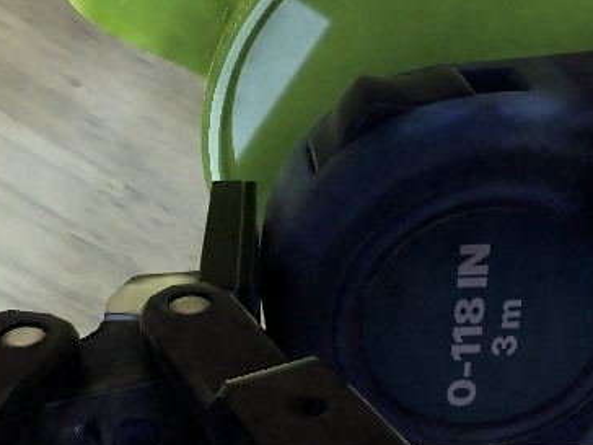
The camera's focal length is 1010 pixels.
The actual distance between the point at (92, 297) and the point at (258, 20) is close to 14.9 centimetres.
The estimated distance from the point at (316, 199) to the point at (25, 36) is 15.8 centimetres.
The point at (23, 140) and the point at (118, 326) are 16.4 centimetres apart.
